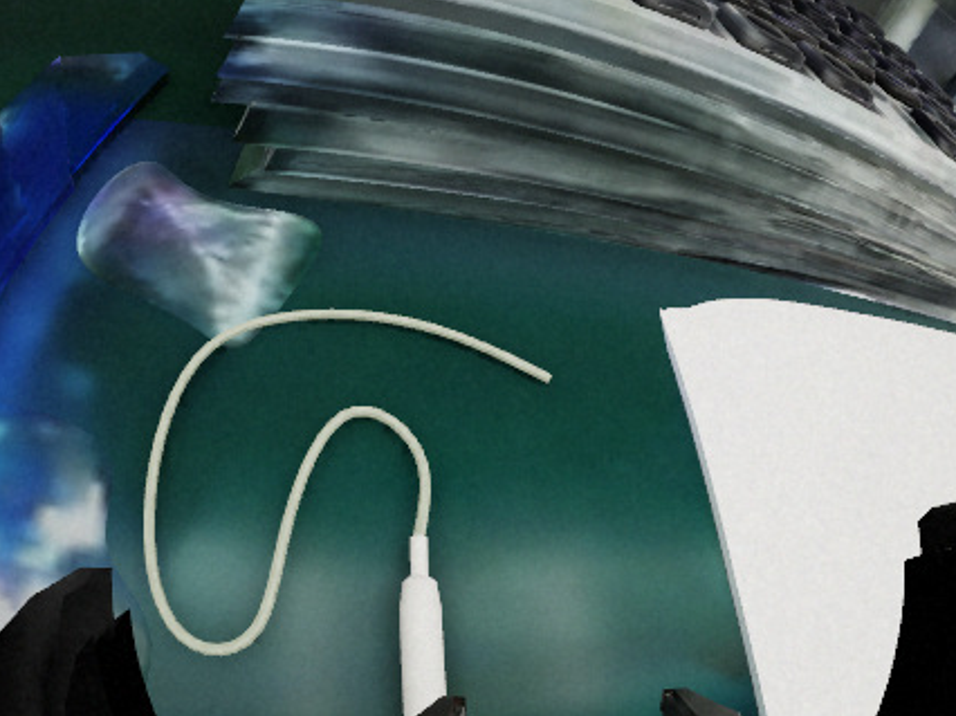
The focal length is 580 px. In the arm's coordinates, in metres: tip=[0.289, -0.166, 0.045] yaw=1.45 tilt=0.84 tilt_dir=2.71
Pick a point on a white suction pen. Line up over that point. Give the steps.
White suction pen: pixel (423, 598)
Spot straight below the gripper: (489, 710)
Error right in the image ≈ -0.023 m
Error up in the image ≈ 0.030 m
Image right, in the arm's axes = (cos(yaw), sin(yaw)) = (cos(1.45), sin(1.45)) = (0.121, 0.993)
Image up, in the arm's axes = (-sin(yaw), cos(yaw)) = (-0.993, 0.121)
Move = error right × image right + error up × image up = -0.023 × (0.121, 0.993) + 0.030 × (-0.993, 0.121) = (-0.033, -0.019) m
Goal = tip + move = (0.289, -0.166) + (-0.033, -0.019) = (0.256, -0.185) m
Distance to move = √((-0.033)² + (-0.019)²) = 0.038 m
Lined up before the move (within 0.02 m)? 0.038 ≥ 0.02, so no
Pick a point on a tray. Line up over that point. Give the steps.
Tray: pixel (398, 140)
Spot straight below the gripper: (489, 710)
Error right in the image ≈ -0.059 m
Error up in the image ≈ 0.201 m
Image right, in the arm's axes = (cos(yaw), sin(yaw)) = (cos(1.45), sin(1.45)) = (0.121, 0.993)
Image up, in the arm's axes = (-sin(yaw), cos(yaw)) = (-0.993, 0.121)
Move = error right × image right + error up × image up = -0.059 × (0.121, 0.993) + 0.201 × (-0.993, 0.121) = (-0.207, -0.034) m
Goal = tip + move = (0.289, -0.166) + (-0.207, -0.034) = (0.082, -0.200) m
Distance to move = √((-0.207)² + (-0.034)²) = 0.210 m
Lined up before the move (within 0.02 m)? 0.210 ≥ 0.02, so no
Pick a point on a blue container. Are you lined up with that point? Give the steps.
Blue container: pixel (63, 115)
Spot straight below the gripper: (489, 710)
Error right in the image ≈ -0.245 m
Error up in the image ≈ 0.217 m
Image right, in the arm's axes = (cos(yaw), sin(yaw)) = (cos(1.45), sin(1.45)) = (0.121, 0.993)
Image up, in the arm's axes = (-sin(yaw), cos(yaw)) = (-0.993, 0.121)
Move = error right × image right + error up × image up = -0.245 × (0.121, 0.993) + 0.217 × (-0.993, 0.121) = (-0.245, -0.217) m
Goal = tip + move = (0.289, -0.166) + (-0.245, -0.217) = (0.044, -0.383) m
Distance to move = √((-0.245)² + (-0.217)²) = 0.327 m
Lined up (within 0.02 m)? 0.327 ≥ 0.02, so no
